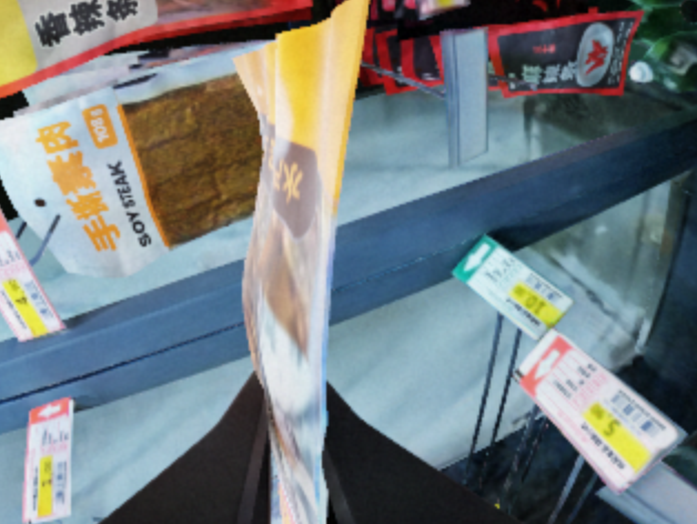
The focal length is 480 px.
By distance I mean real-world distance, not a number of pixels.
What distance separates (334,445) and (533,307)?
266 millimetres

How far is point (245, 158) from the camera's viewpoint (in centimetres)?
35.7

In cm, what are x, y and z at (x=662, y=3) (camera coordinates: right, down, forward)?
(34.7, -26.8, 39.1)

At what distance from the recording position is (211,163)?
1.133 ft

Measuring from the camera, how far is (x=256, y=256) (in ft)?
0.316

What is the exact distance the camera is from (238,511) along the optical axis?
5.2 cm

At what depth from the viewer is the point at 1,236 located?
23.6 cm

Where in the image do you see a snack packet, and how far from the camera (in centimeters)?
(307, 192), 7.0 centimeters

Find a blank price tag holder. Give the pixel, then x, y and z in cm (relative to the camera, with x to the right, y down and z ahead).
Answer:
(678, 509), at (17.0, 12.3, 18.3)

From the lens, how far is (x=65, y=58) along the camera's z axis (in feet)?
0.869

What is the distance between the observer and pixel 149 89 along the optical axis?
29.4 cm

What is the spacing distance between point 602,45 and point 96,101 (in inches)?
18.15

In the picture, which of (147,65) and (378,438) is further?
(147,65)

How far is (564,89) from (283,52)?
1.559 feet

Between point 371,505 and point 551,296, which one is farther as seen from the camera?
point 551,296

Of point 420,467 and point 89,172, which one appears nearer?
point 420,467

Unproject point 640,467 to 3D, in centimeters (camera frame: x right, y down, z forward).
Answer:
(14.9, 10.2, 19.8)

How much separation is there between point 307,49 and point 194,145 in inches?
11.16

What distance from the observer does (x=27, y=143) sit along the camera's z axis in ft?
0.915
